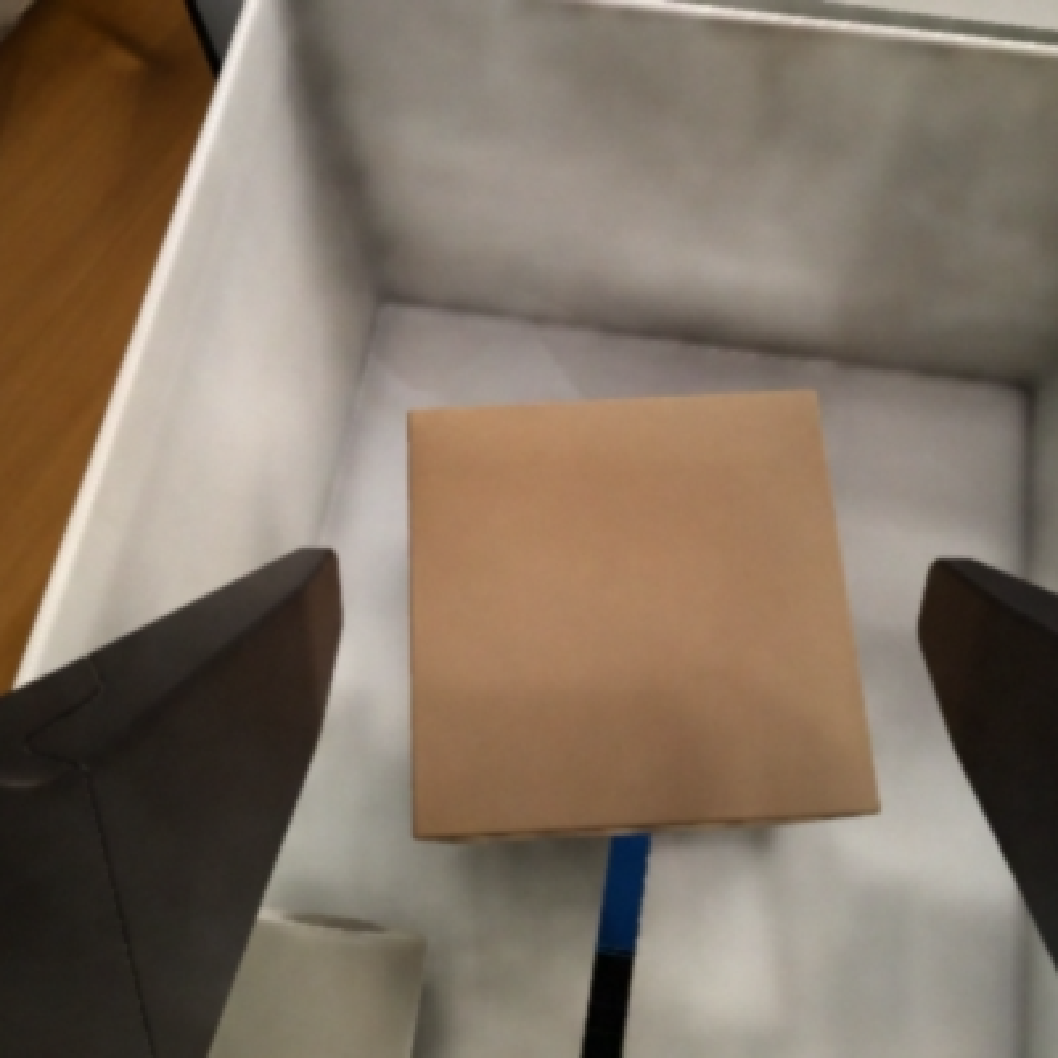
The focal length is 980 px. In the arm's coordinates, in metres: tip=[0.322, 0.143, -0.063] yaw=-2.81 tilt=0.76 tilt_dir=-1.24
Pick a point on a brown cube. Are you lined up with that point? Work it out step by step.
Brown cube: pixel (591, 562)
Going straight down, the gripper lands at: (619, 630)
Gap right in the picture ≈ -0.004 m
Gap up in the picture ≈ 0.010 m
Picture right, in the arm's axes = (cos(yaw), sin(yaw)) = (cos(-2.81), sin(-2.81)) = (-0.946, -0.326)
Picture up, in the arm's axes = (-sin(yaw), cos(yaw)) = (0.326, -0.946)
Move = gap right × picture right + gap up × picture up = -0.004 × (-0.946, -0.326) + 0.010 × (0.326, -0.946) = (0.007, -0.008) m
New position = tip + move = (0.322, 0.143) + (0.007, -0.008) = (0.329, 0.135) m
Length of the move = √(0.007² + (-0.008)²) = 0.011 m
Lined up (within 0.02 m)? 0.011 < 0.02, so yes
